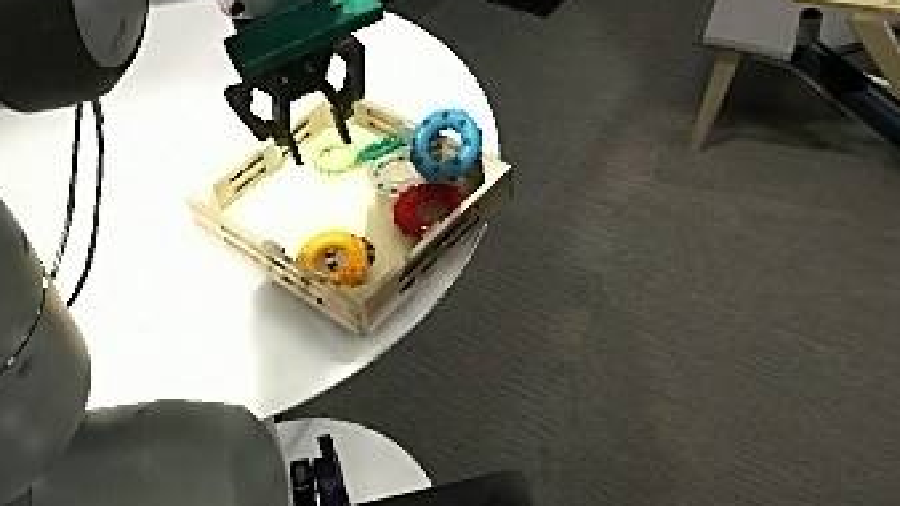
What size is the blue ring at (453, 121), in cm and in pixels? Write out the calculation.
Actual size ≈ 9.2 cm
Edge pixels: (446, 109), (446, 181)
Apparent size = 181 - 109 = 72 px
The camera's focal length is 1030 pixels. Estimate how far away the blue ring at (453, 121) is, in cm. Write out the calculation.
Distance from the camera = focal length * actual size / apparent size = 1030 * 9.2 / 72 = 131.6 cm
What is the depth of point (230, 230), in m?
1.25
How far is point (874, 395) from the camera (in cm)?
217.0
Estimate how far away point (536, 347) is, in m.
2.40
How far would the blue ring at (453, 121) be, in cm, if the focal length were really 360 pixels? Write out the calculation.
Distance from the camera = focal length * actual size / apparent size = 360 * 9.2 / 72 = 46.0 cm
